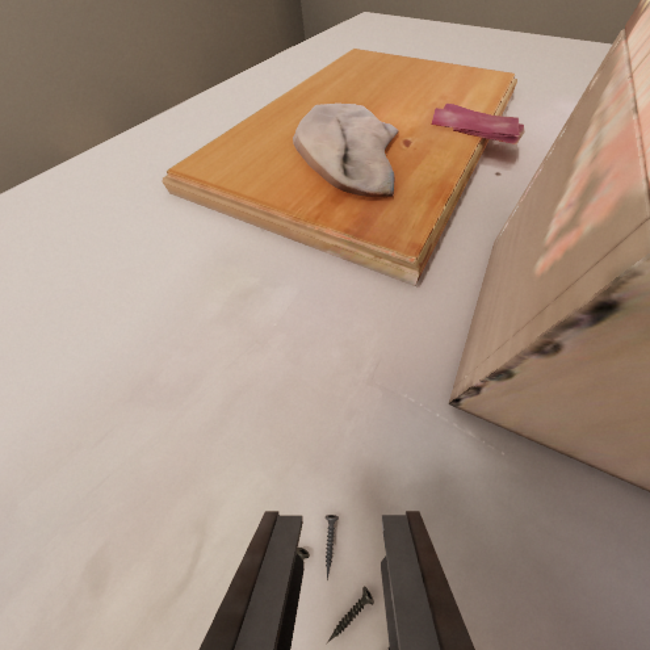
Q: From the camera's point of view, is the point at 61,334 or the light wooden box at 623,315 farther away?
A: point at 61,334
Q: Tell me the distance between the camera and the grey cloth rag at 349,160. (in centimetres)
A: 25.1
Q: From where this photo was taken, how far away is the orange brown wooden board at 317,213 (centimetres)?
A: 23.3
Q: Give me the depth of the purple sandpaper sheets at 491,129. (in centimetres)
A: 27.6
